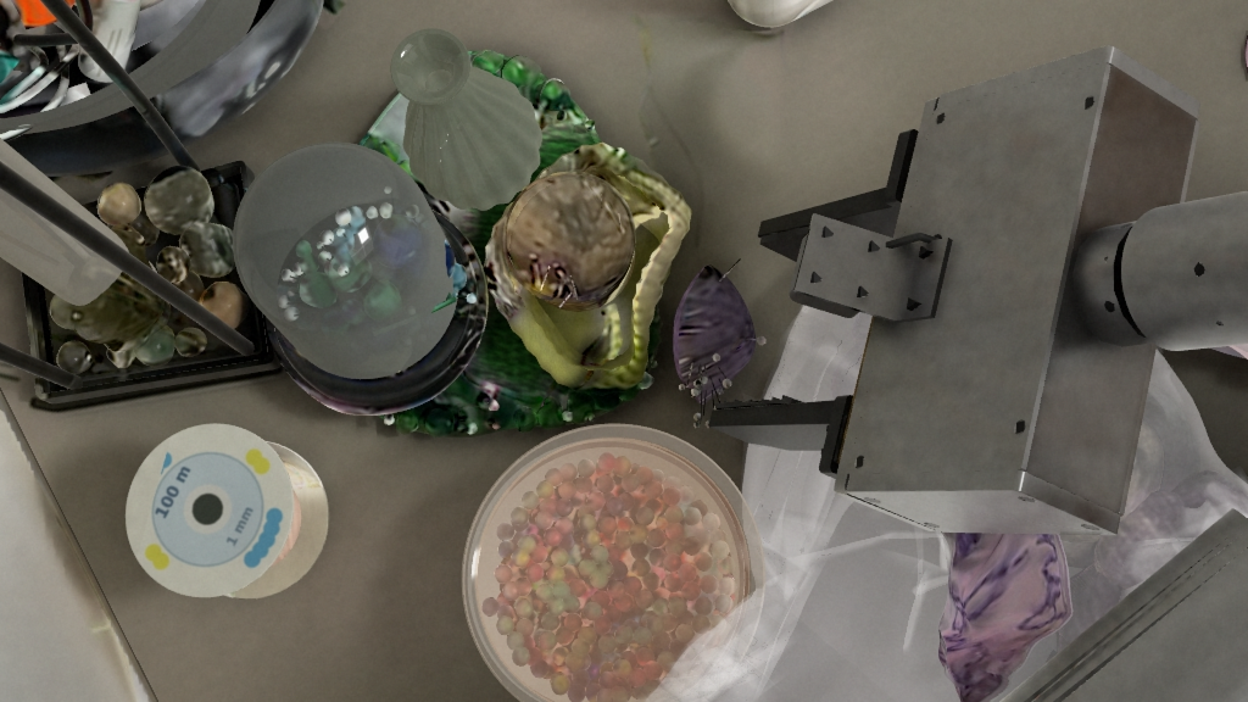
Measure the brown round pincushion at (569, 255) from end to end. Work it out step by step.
True span: about 5.6 cm
Endpoints: (569, 172), (569, 310)
Apparent span = 310 - 172 = 138 px
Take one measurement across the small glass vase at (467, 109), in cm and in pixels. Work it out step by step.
True span: about 5.0 cm
Endpoints: (409, 164), (502, 78)
Apparent span = sqrt((502 - 409)^2 + (164 - 78)^2) = 127 px
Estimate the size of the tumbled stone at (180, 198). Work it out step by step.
True span: about 2.8 cm
Endpoints: (146, 213), (209, 186)
Apparent span = sqrt((209 - 146)^2 + (213 - 186)^2) = 69 px
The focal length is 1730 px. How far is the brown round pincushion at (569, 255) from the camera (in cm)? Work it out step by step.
Depth = focal length * true span / apparent span = 1730 * 5.6 / 138 = 70.2 cm
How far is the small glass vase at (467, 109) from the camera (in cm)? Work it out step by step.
Depth = focal length * true span / apparent span = 1730 * 5.0 / 127 = 68.1 cm
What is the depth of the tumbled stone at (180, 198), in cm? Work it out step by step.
Depth = focal length * true span / apparent span = 1730 * 2.8 / 69 = 70.2 cm
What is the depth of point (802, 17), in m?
0.737
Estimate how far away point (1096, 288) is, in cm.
50.1
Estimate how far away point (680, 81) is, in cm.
73.6
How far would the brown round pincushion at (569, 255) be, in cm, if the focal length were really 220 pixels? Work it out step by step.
Depth = focal length * true span / apparent span = 220 * 5.6 / 138 = 8.9 cm
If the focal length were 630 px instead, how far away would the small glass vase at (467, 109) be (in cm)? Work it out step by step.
Depth = focal length * true span / apparent span = 630 * 5.0 / 127 = 24.8 cm
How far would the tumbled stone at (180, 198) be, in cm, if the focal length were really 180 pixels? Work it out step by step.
Depth = focal length * true span / apparent span = 180 * 2.8 / 69 = 7.3 cm
